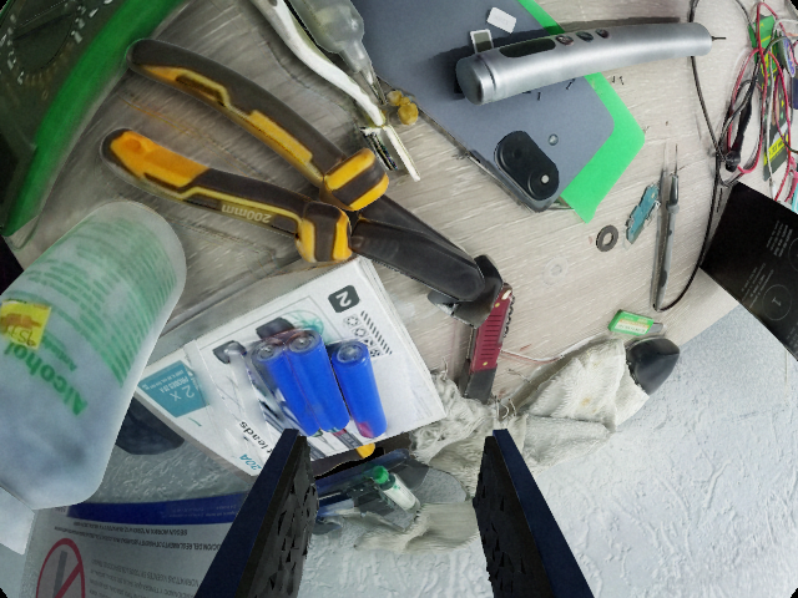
Query: For the gripper to line up with the silver electric screwdriver located at <627, 49>, what vertical move in the gripper frame is needed, in mm? Number only. Count up as positive.
Result: 148
Query: Sideways, where's the silver electric screwdriver located at <627, 49> compared to the fingertips, in mm? Number only. Count right as positive.
Result: 106
Query: Relative to where the hand is now, is the white cloth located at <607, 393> left or right?
Result: right
